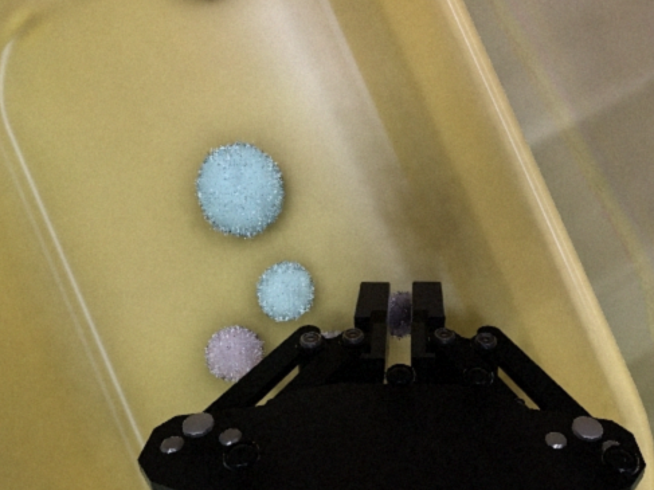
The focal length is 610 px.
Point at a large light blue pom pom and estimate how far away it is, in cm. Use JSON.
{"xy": [223, 185], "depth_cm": 18.3}
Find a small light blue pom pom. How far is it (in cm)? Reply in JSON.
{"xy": [278, 287], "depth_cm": 19.0}
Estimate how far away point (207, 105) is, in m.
0.21
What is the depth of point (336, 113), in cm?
20.9
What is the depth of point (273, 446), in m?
0.11
